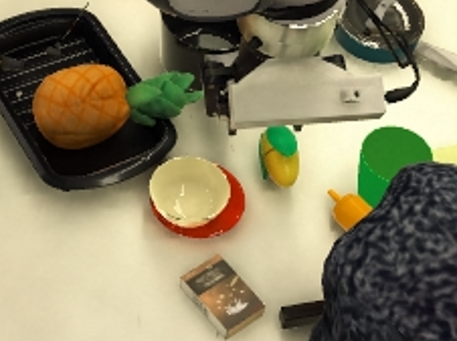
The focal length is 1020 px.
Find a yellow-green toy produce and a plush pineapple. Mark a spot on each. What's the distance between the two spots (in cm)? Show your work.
Yellow-green toy produce: at (286, 170), depth: about 108.4 cm
Plush pineapple: at (81, 120), depth: about 104.6 cm
Gap across the image: about 21.4 cm
Depth gap = 108.4 - 104.6 = 3.8 cm
Straight-line distance = sqrt(gap across the image^2 + depth gap^2) = sqrt(21.4^2 + 3.8^2) = 21.7 cm
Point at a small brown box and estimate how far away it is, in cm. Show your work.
Location: (227, 291)
Edge pixels: (196, 266), (248, 326)
Span in the image = sqrt((248 - 196)^2 + (326 - 266)^2) = 79 px
True span: about 7.9 cm
Depth = focal length * true span / span in the image = 1020 * 7.9 / 79 = 102.0 cm
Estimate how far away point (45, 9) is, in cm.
116.6
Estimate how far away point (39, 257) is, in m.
1.011
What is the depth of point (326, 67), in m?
0.886
